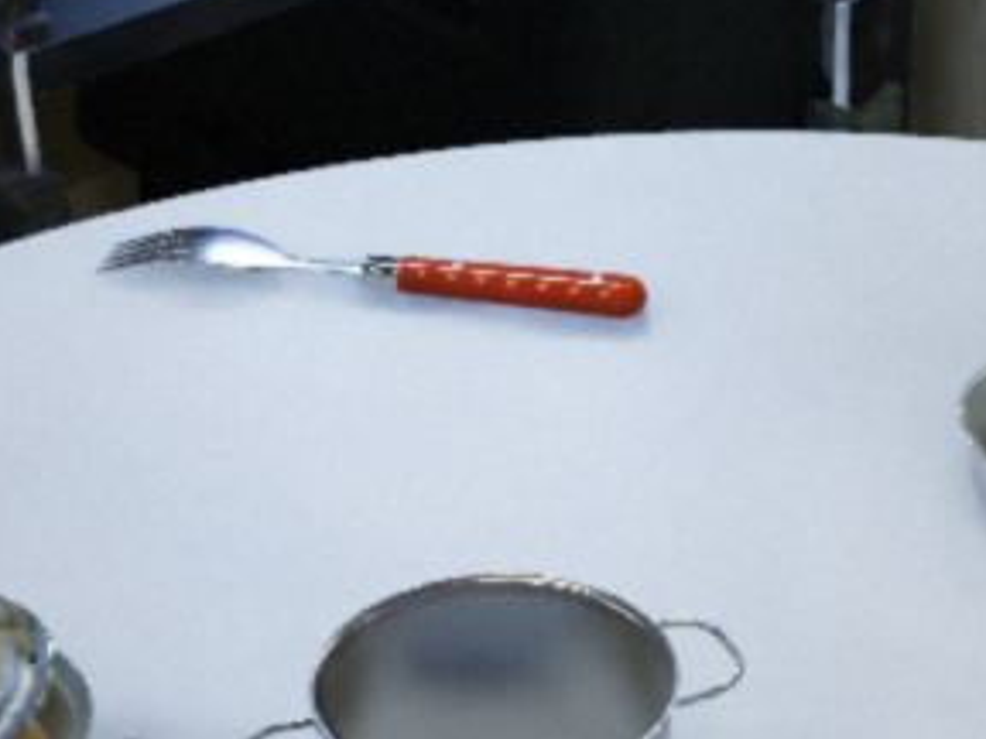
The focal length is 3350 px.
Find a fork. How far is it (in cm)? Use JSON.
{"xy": [511, 285], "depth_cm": 116.0}
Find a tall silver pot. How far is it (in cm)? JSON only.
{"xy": [463, 685], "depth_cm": 91.2}
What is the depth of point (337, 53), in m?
2.415
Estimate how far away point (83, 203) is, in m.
2.758
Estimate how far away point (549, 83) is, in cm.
226.0
